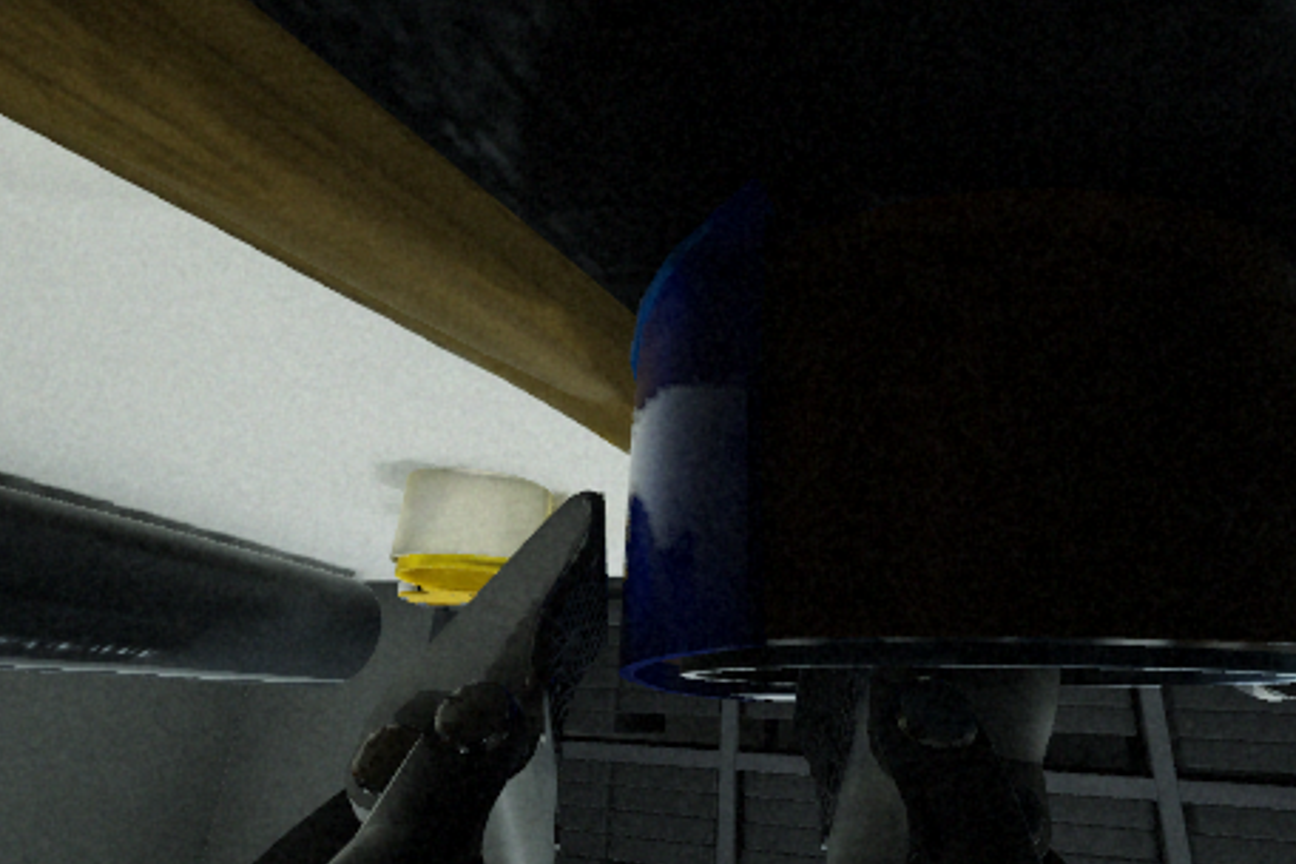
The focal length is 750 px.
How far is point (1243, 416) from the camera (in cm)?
7.2
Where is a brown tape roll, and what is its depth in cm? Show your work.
Location: (956, 370)
Opposite edges: (1044, 187), (1044, 667)
Size in the image = 667 - 187 = 480 px
Real size ≈ 4.8 cm
Depth = focal length × real size / size in the image = 750 × 4.8 / 480 = 7.5 cm
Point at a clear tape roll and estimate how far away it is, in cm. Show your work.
Location: (453, 527)
Opposite edges: (468, 469), (473, 553)
Size in the image = √((473 - 468)² + (553 - 469)²) = 84 px
Real size ≈ 4.4 cm
Depth = focal length × real size / size in the image = 750 × 4.4 / 84 = 39.3 cm
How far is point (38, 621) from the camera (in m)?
0.452
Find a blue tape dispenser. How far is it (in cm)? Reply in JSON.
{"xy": [697, 336], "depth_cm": 9.2}
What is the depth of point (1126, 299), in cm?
7.4
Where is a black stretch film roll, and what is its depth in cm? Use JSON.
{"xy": [160, 589], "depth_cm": 52.2}
